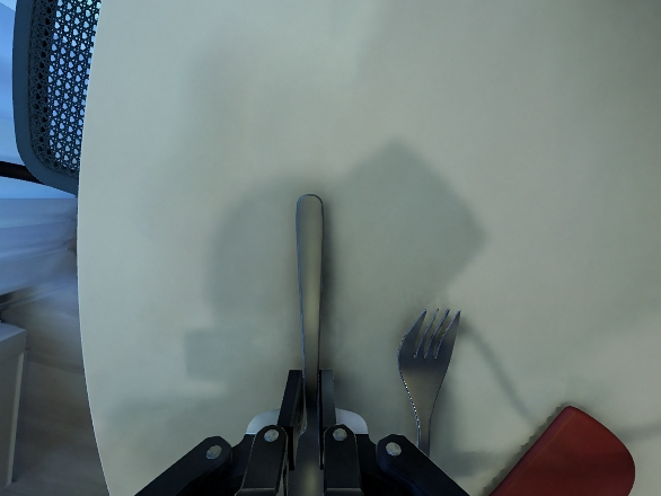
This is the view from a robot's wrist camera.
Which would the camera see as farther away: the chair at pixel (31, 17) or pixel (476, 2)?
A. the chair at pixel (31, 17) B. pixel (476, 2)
A
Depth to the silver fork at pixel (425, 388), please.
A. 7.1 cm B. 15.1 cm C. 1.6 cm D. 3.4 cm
B
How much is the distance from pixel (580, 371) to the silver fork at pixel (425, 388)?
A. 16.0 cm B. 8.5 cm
B
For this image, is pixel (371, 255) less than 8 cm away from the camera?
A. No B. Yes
A
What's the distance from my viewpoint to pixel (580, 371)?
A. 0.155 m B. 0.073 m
A
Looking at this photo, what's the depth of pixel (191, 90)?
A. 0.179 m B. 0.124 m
B
